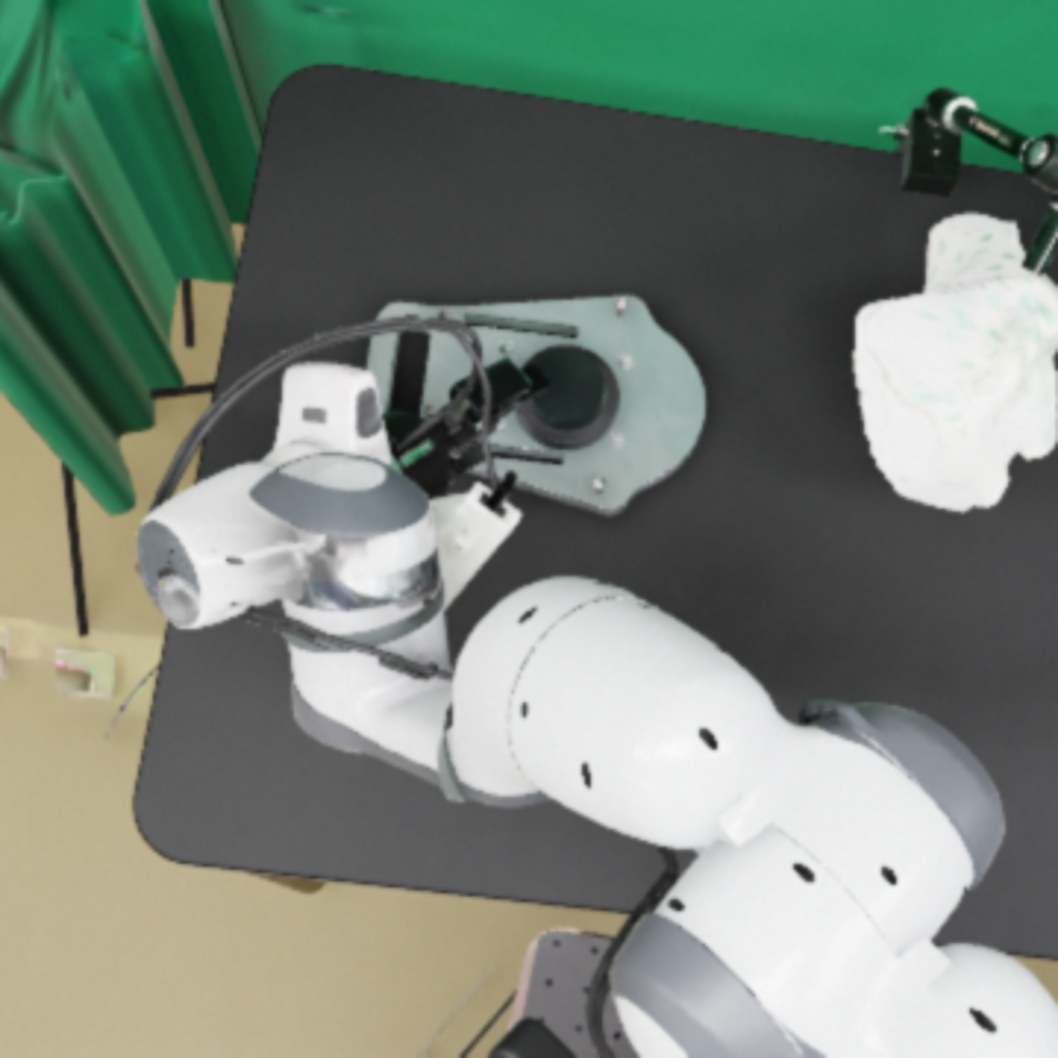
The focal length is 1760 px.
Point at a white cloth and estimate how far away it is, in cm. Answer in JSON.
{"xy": [965, 404], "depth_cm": 131.6}
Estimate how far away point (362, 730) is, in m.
1.071
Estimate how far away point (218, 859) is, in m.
1.362
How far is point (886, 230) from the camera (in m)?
1.571
